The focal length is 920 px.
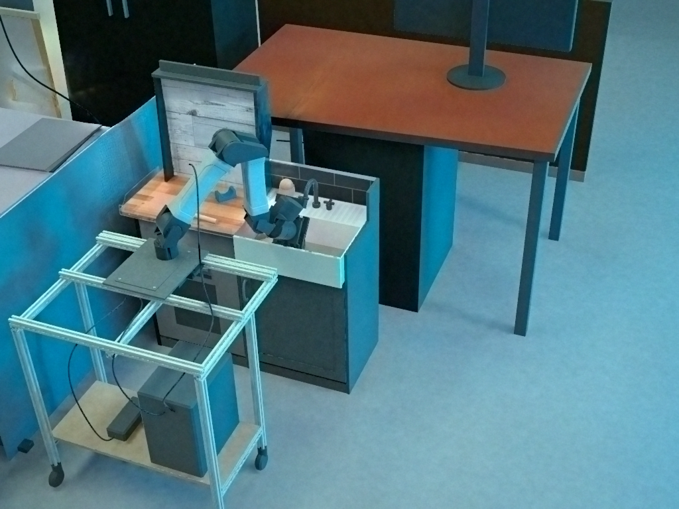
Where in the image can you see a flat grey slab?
(40, 140)

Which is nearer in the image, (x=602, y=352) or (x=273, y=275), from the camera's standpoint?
(x=273, y=275)

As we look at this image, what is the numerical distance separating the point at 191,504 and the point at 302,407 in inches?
18.67

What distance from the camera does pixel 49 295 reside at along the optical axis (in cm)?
238.8

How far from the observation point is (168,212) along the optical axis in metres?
2.430

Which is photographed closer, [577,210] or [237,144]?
[237,144]

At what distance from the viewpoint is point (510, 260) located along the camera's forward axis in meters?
3.467

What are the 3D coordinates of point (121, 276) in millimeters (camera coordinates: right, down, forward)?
(-571, 58, 2398)

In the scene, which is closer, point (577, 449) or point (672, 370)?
point (577, 449)

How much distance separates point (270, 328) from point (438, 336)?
0.610 meters

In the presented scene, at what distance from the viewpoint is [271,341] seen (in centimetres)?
289.1

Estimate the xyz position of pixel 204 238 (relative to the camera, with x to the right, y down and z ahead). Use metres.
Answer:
(-0.405, -0.047, 2.752)

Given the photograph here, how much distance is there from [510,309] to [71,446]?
153.1 cm

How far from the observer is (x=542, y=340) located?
3.089m

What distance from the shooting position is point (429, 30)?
309.1 centimetres

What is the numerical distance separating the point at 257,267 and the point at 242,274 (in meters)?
0.045

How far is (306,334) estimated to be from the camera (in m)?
2.815

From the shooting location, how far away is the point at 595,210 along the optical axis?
3742 mm
